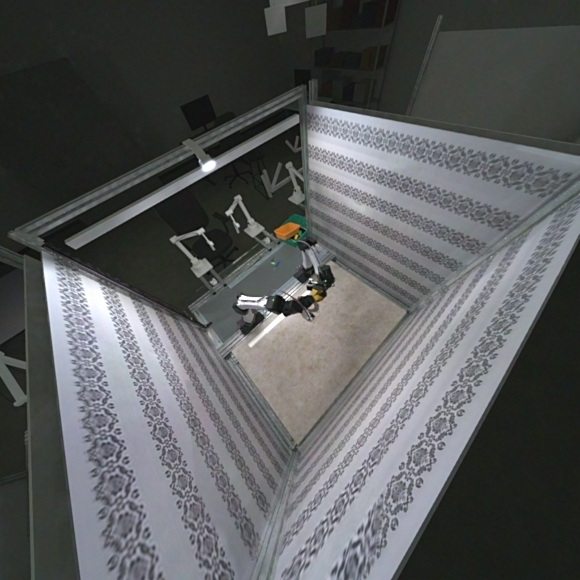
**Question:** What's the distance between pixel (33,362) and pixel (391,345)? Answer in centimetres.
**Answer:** ~140 cm

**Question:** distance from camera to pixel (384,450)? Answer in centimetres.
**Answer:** ~36 cm

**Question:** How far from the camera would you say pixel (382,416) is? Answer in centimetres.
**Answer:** ~49 cm

